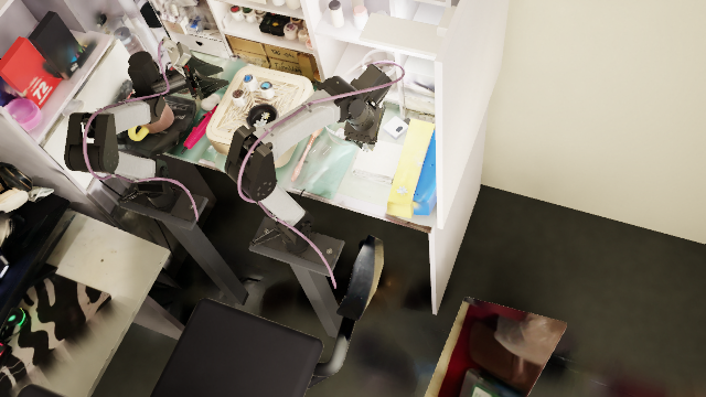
Q: I'm wondering how far pixel (396, 396) is from the beige slatted plastic cover near (216, 141).
1. 5.1 ft 2. 3.5 ft
A: 2. 3.5 ft
Q: Farther one, pixel (567, 339) or the beige slatted plastic cover near (216, 141)?
1. pixel (567, 339) 2. the beige slatted plastic cover near (216, 141)
A: 1. pixel (567, 339)
Q: closer one? the upright black box near (59, 43) / pixel (396, 396)
1. pixel (396, 396) 2. the upright black box near (59, 43)
A: 2. the upright black box near (59, 43)
Q: Where along the depth axis is the office chair near (281, 353), counting from the camera?
1. 1.9 ft 2. 5.8 ft 3. 3.3 ft
A: 2. 5.8 ft
Q: How far does the red box near (27, 75) lie from the point of view of this shot?
1. 2.1 ft 2. 5.1 ft 3. 3.3 ft 4. 1.4 ft
A: 2. 5.1 ft
Q: Now find how far the office chair near (281, 353) is from the upright black box near (59, 43).
1. 5.2 ft 2. 3.3 ft 3. 2.1 ft 4. 8.2 ft
A: 2. 3.3 ft
Q: For this image, determine the depth of the dark red container near (516, 347).
1. 2.8 ft 2. 5.6 ft 3. 1.4 ft
A: 2. 5.6 ft
